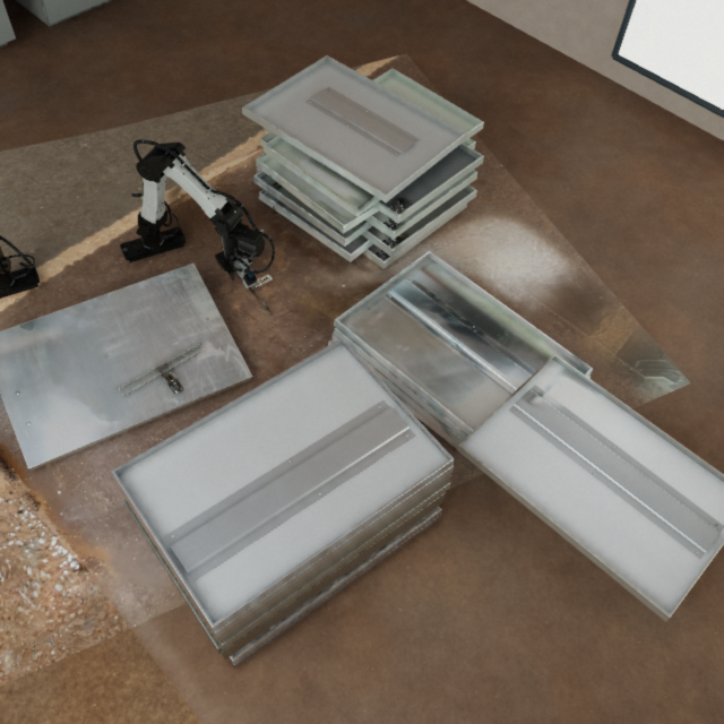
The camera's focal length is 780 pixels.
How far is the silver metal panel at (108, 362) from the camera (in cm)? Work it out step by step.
Actual size ≈ 63.3 cm
Edges: (4, 405), (221, 316)
Size in pixels = √((221 - 4)² + (405 - 316)²) = 235 px
Depth = focal length · actual size / size in pixels = 780 · 63.3 / 235 = 210.1 cm
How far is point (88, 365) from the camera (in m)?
2.177
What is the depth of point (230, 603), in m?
1.560
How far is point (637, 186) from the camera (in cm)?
281.3
